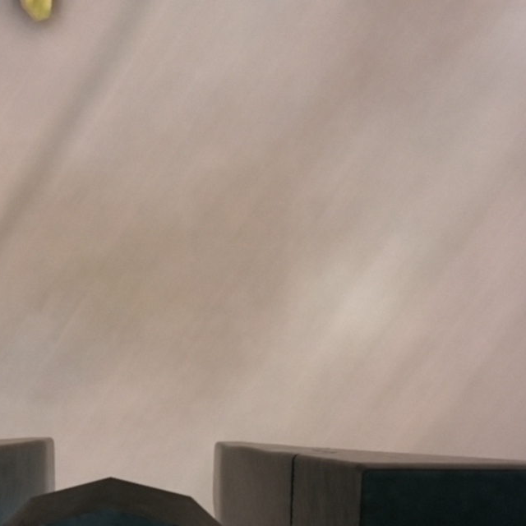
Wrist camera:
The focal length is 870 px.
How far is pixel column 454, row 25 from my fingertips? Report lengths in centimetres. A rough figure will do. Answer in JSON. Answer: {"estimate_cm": 17}
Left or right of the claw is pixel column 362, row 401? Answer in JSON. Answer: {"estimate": "right"}
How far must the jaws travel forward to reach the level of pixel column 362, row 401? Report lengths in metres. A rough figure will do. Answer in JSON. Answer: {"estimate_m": 0.11}
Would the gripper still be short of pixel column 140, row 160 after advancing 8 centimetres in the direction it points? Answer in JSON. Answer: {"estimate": true}
